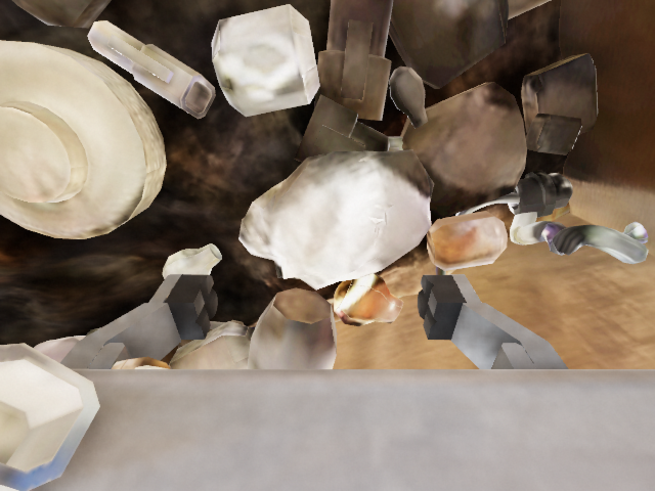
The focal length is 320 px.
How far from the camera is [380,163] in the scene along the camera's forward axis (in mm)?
122

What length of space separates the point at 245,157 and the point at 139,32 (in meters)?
0.069

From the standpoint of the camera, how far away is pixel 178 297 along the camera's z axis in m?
0.104

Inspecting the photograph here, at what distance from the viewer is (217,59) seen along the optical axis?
3.89 inches

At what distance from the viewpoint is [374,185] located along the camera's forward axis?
0.409 ft

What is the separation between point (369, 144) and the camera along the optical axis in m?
0.125

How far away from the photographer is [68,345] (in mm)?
89

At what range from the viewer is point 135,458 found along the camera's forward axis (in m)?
0.055

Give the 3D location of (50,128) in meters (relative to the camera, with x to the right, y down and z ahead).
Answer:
(-0.075, -0.032, 0.086)

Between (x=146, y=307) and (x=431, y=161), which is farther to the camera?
(x=431, y=161)

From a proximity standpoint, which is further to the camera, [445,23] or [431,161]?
[431,161]

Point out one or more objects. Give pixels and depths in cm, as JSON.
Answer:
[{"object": "small orange-brown block", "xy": [449, 242], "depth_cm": 19.0}]

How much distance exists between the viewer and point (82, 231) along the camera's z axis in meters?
0.106

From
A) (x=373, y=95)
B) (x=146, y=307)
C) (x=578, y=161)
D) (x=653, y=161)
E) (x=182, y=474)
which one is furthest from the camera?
(x=578, y=161)

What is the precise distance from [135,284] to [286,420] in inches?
7.78

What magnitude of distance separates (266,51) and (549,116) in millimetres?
120

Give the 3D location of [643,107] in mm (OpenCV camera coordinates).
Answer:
(160, -70, 160)

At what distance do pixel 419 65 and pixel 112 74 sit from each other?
108 millimetres
